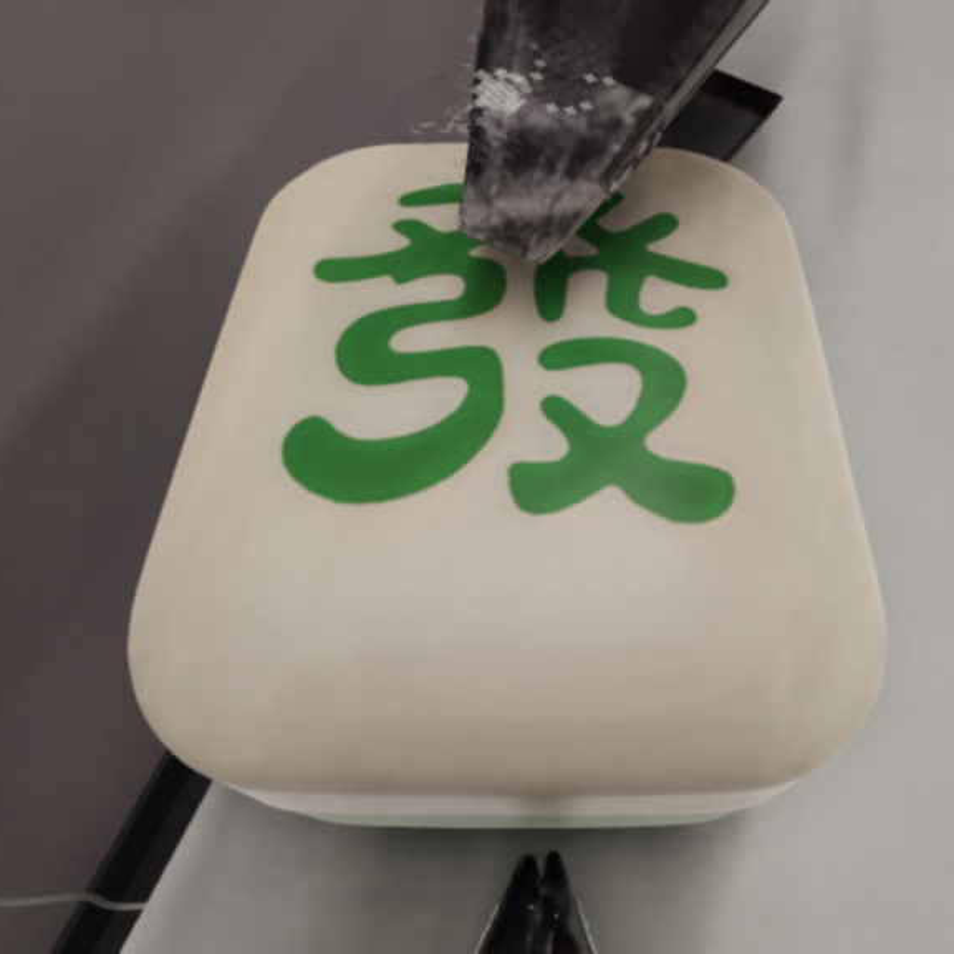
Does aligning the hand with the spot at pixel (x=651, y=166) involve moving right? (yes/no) Yes
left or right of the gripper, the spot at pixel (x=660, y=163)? Right
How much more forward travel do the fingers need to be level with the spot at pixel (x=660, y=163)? 2.0 inches
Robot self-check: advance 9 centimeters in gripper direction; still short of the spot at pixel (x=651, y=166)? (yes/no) No
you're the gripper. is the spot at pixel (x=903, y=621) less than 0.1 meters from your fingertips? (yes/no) Yes
